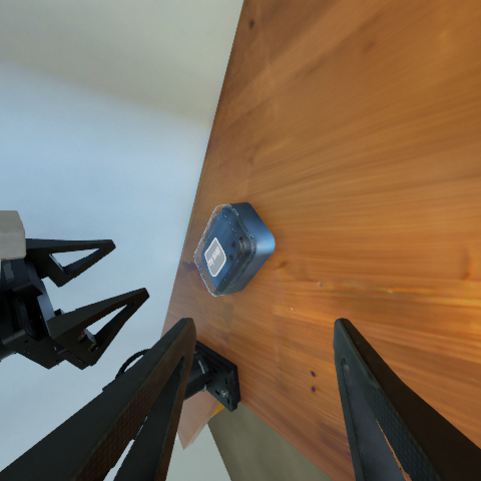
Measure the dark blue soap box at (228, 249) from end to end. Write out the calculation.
Physical span ≈ 12.6 cm
Opposite edges: (204, 281), (257, 213)
Span in pixels = sqrt((257 - 204)^2 + (281 - 213)^2) = 86 px
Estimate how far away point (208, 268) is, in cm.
30.6
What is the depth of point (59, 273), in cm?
26.1
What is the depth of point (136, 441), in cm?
7.4
